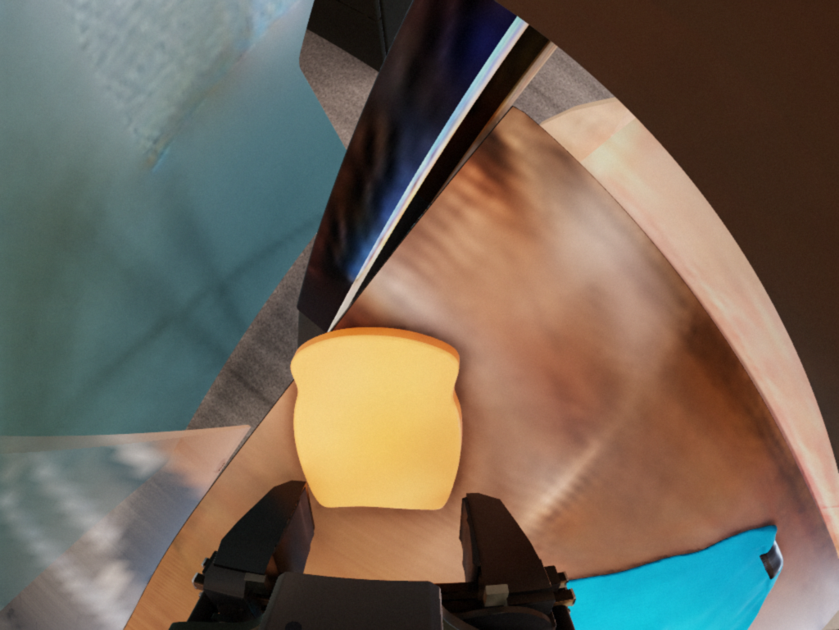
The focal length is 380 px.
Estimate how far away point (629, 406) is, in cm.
13.1
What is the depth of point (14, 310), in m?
0.164
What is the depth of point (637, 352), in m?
0.129
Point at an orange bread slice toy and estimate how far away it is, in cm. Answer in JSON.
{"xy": [376, 449], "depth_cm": 11.9}
